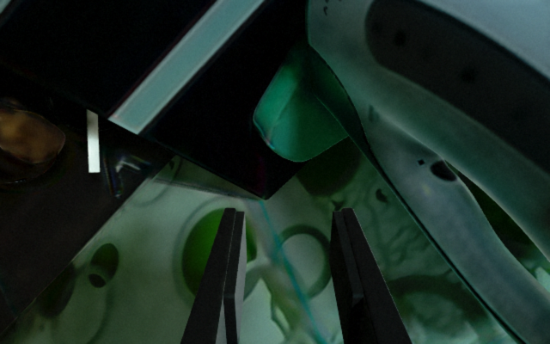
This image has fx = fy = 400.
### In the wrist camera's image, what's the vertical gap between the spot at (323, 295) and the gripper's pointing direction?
0.149 m down

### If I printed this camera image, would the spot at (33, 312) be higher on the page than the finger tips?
No

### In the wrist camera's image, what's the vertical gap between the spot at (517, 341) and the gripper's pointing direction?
0.076 m down

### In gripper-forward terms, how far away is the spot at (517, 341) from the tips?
Approximately 0.017 m

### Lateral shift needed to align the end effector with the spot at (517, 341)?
0.113 m to the right

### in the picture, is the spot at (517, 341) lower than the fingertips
Yes

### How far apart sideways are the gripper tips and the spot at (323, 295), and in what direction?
0.034 m to the right

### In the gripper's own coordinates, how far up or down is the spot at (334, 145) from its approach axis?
0.059 m down

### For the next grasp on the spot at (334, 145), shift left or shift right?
Right

